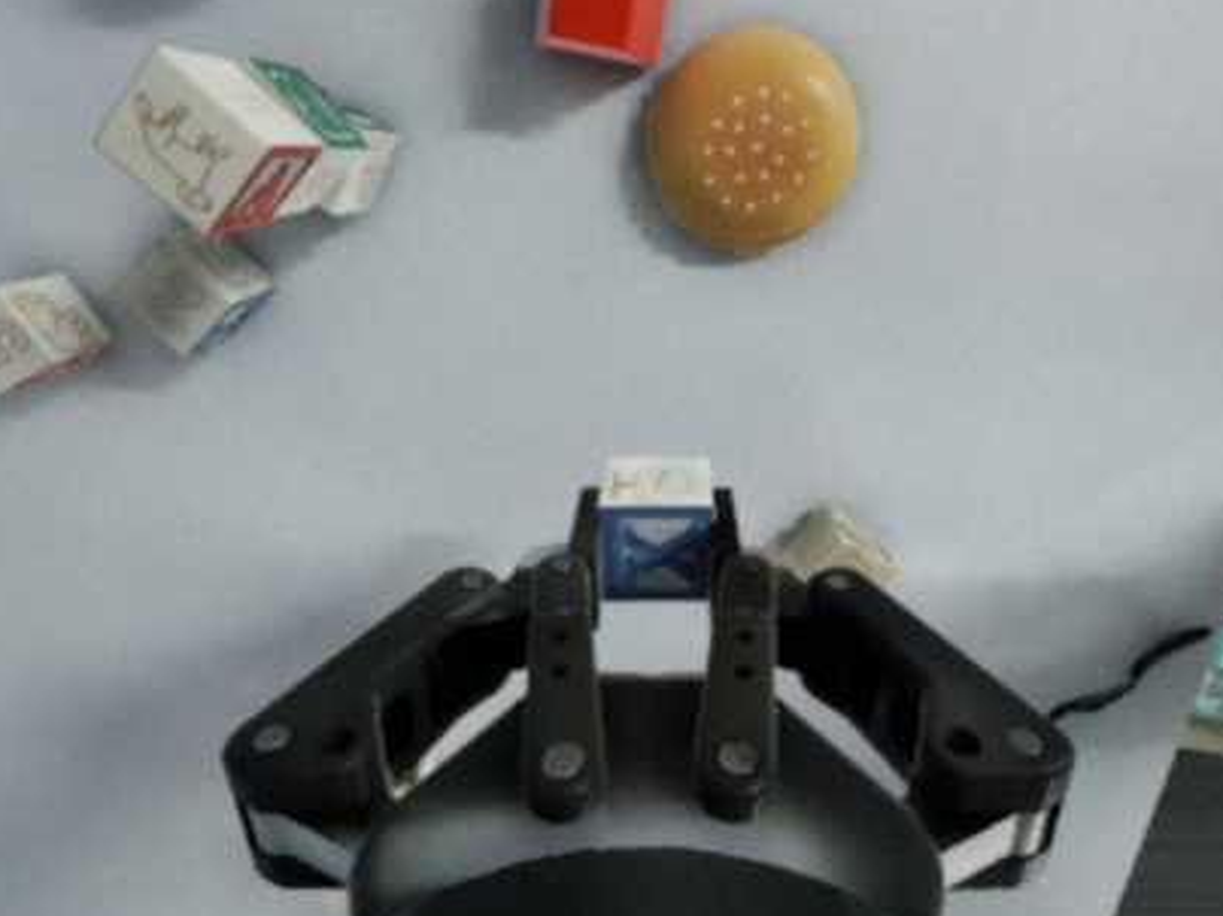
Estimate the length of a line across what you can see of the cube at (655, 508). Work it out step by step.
Real size ≈ 3.9 cm
Opposite edges: (655, 458), (655, 600)
Size in the image = 600 - 458 = 142 px
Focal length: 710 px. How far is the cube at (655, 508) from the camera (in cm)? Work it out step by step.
Depth = focal length · real size / size in the image = 710 · 3.9 / 142 = 19.5 cm
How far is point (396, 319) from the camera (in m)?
0.27
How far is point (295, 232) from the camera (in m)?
0.26
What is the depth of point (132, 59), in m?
0.24
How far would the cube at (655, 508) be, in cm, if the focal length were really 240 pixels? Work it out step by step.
Depth = focal length · real size / size in the image = 240 · 3.9 / 142 = 6.6 cm
